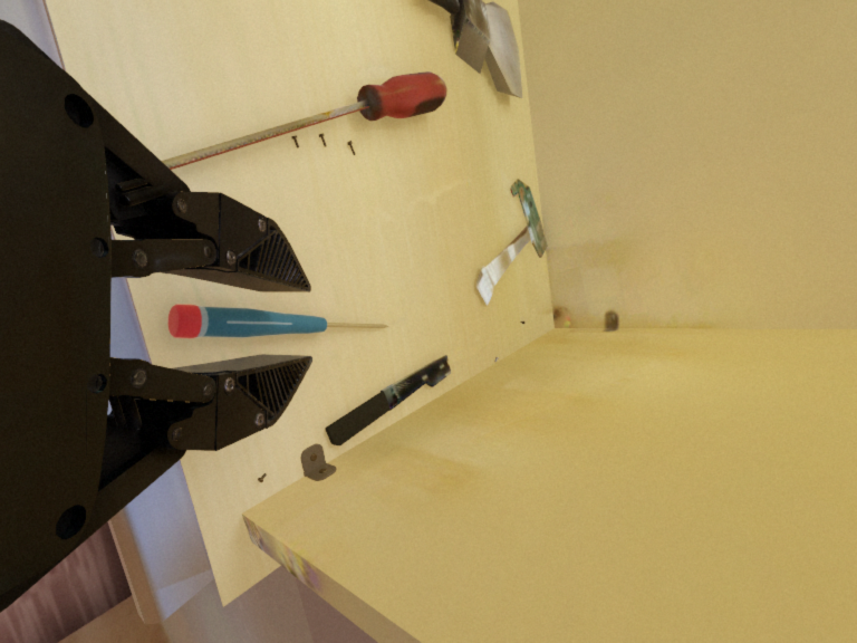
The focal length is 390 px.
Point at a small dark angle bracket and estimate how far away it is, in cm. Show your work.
Location: (314, 454)
Opposite edges: (304, 448), (324, 478)
Size in pixels = sqrt((324 - 304)^2 + (478 - 448)^2) = 36 px
True size ≈ 2.1 cm
Depth = focal length * true size / size in pixels = 390 * 2.1 / 36 = 22.8 cm
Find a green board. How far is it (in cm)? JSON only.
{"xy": [530, 233], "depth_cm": 45.3}
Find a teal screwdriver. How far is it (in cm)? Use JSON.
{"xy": [233, 325], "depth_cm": 18.8}
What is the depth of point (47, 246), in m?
0.06
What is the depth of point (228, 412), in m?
0.13
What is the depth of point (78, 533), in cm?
6.5
